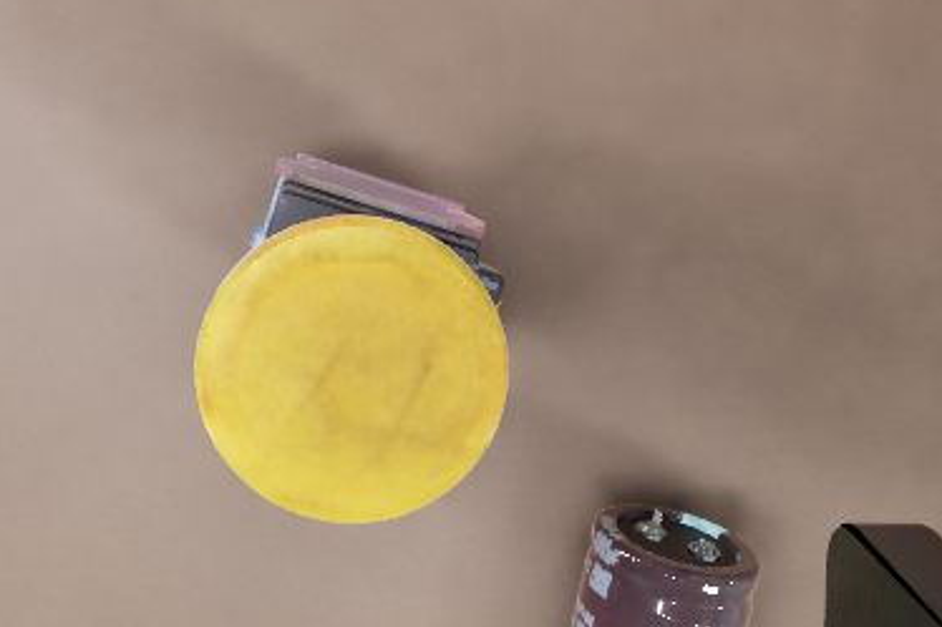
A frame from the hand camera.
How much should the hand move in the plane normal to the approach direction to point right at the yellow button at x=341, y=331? left by 4 mm, up by 7 mm
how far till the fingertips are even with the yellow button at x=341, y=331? ~52 mm
